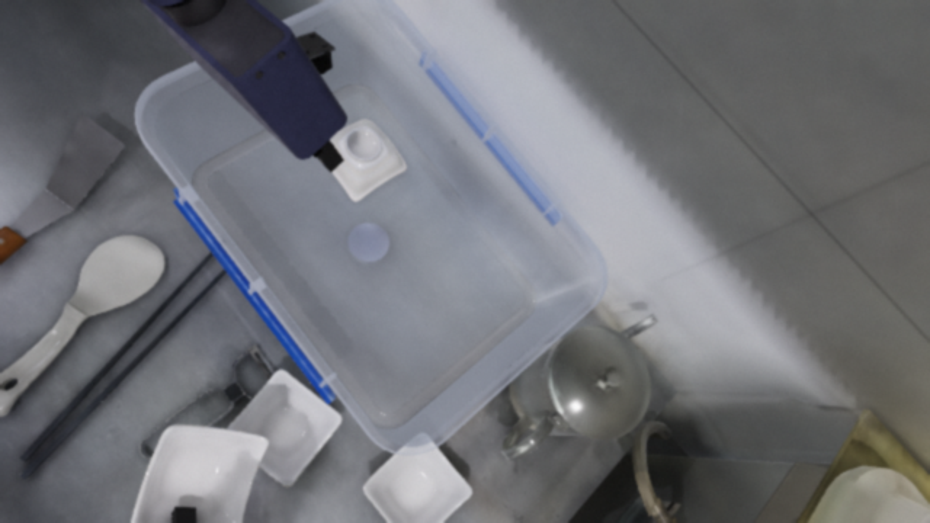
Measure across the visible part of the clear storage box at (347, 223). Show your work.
Real size: about 30.0 cm
Edge pixels: (247, 300), (490, 116)
Size in the image = sqrt((490 - 247)^2 + (300 - 116)^2) = 305 px
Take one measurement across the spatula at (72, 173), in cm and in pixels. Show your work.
Real size: about 14.4 cm
Edge pixels: (20, 248), (104, 129)
Size in the image = sqrt((104 - 20)^2 + (248 - 129)^2) = 146 px
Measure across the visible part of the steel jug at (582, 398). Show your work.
Real size: about 9.8 cm
Edge pixels: (568, 334), (592, 438)
Size in the image = sqrt((592 - 568)^2 + (438 - 334)^2) = 107 px
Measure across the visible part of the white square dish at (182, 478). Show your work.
Real size: about 8.2 cm
Edge pixels: (147, 469), (251, 488)
Size in the image = sqrt((251 - 147)^2 + (488 - 469)^2) = 106 px
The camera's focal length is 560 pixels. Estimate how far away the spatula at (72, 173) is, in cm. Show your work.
Depth = focal length * real size / size in the image = 560 * 14.4 / 146 = 55.2 cm
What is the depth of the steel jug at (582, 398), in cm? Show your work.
Depth = focal length * real size / size in the image = 560 * 9.8 / 107 = 51.3 cm
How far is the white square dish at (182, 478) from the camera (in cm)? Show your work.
Depth = focal length * real size / size in the image = 560 * 8.2 / 106 = 43.3 cm
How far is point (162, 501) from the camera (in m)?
0.440
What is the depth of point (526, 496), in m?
0.622
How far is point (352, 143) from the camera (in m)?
0.642
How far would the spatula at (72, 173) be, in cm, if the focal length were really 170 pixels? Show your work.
Depth = focal length * real size / size in the image = 170 * 14.4 / 146 = 16.8 cm
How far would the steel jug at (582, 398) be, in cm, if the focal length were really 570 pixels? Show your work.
Depth = focal length * real size / size in the image = 570 * 9.8 / 107 = 52.2 cm
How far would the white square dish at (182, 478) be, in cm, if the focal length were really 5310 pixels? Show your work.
Depth = focal length * real size / size in the image = 5310 * 8.2 / 106 = 410.8 cm
